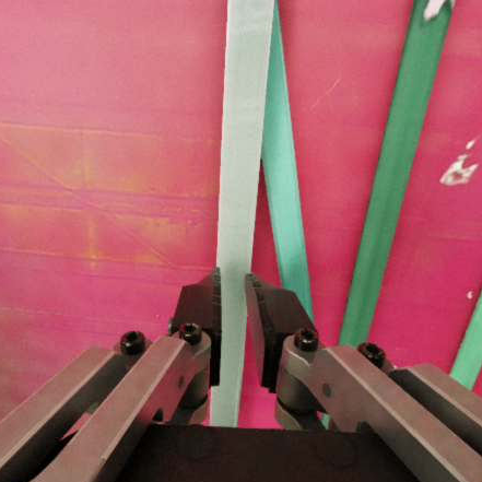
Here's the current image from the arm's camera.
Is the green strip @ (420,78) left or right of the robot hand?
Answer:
For the green strip @ (420,78), it's right.
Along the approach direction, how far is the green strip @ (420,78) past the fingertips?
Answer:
Roughly 27 mm.
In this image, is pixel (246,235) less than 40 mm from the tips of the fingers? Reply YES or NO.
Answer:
YES
